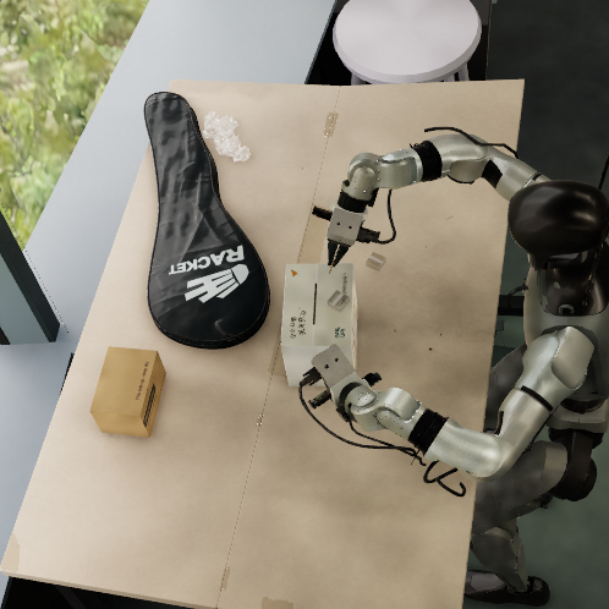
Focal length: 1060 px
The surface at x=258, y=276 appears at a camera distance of 2.04 m.
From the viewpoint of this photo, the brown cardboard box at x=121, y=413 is 1.84 m away.
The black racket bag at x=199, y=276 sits 2.05 m from the camera.
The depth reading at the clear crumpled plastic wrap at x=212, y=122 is 2.28 m.
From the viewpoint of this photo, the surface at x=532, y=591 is 2.44 m away.
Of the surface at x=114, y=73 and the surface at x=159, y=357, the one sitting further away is the surface at x=114, y=73.
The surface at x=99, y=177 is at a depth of 2.66 m.
